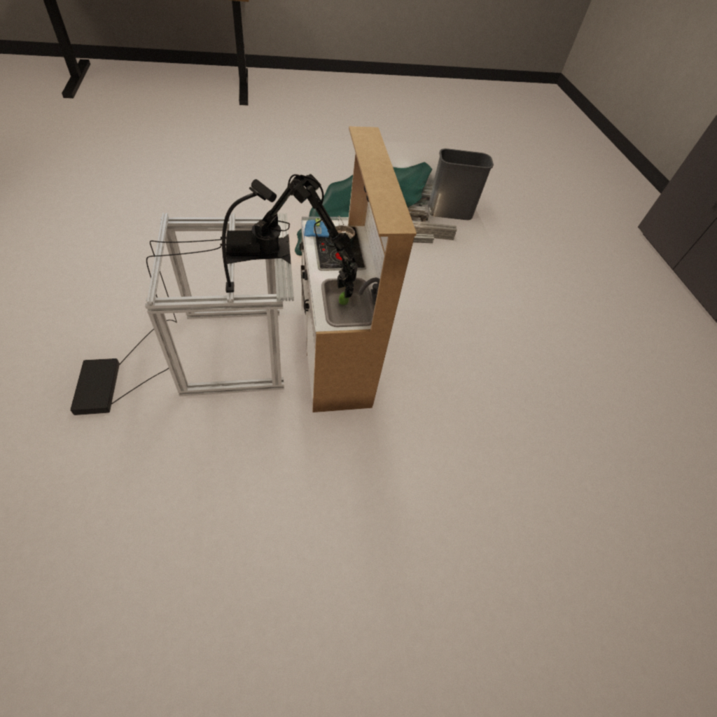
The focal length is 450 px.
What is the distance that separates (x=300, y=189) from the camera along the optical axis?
55.97 inches

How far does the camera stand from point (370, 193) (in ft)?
4.549

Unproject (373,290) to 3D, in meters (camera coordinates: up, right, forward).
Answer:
(0.255, 0.057, 1.705)

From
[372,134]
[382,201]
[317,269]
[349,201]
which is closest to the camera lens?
[382,201]

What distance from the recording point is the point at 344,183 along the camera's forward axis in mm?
3060

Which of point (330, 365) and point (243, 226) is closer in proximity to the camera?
point (330, 365)

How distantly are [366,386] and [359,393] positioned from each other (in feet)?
0.183

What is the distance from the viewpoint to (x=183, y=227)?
6.026ft

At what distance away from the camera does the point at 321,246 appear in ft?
6.083

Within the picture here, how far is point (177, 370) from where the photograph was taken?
1824 millimetres

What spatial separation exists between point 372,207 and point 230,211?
0.424 metres

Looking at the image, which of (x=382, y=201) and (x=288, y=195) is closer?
(x=382, y=201)

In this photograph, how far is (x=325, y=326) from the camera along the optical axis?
5.237ft

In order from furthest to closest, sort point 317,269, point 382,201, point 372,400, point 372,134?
point 372,400 > point 317,269 > point 372,134 > point 382,201

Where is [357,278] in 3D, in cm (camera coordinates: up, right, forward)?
(31.2, -0.4, 175.6)

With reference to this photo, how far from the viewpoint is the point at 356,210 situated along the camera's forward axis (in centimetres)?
190.8

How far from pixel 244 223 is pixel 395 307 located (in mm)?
780

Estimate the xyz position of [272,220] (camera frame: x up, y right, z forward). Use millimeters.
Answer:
(498, -310, 1634)

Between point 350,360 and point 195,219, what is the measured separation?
859 mm

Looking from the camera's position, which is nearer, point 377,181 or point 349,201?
point 377,181

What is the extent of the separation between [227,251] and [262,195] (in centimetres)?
37.6

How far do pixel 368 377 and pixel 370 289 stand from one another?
35.3 centimetres

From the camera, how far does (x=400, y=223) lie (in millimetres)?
1310
